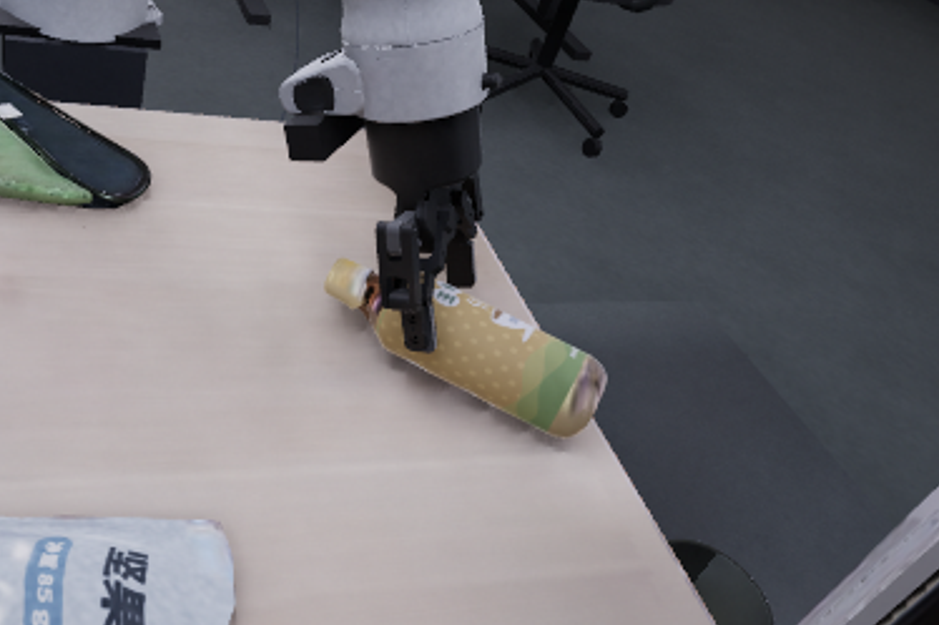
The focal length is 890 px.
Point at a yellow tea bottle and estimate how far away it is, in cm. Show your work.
Location: (515, 377)
Edge pixels: (459, 387), (498, 309)
Apparent size = sqrt((498 - 459)**2 + (387 - 309)**2) = 87 px
Physical size ~ 6.2 cm
Distance = focal length * physical size / apparent size = 890 * 6.2 / 87 = 63.4 cm
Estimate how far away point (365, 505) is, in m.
0.550
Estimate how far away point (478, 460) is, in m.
0.603
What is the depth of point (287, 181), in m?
0.812
